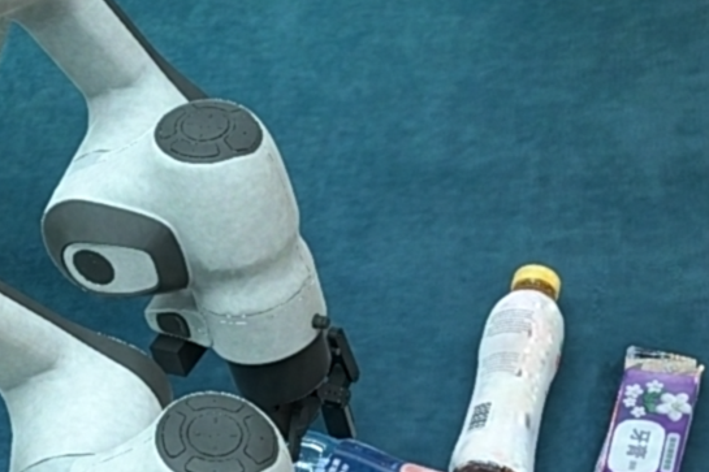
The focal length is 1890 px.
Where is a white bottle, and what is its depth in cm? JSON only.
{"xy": [514, 410], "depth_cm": 147.1}
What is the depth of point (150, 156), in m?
1.25
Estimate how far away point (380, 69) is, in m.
1.81
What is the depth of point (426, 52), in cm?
181.8
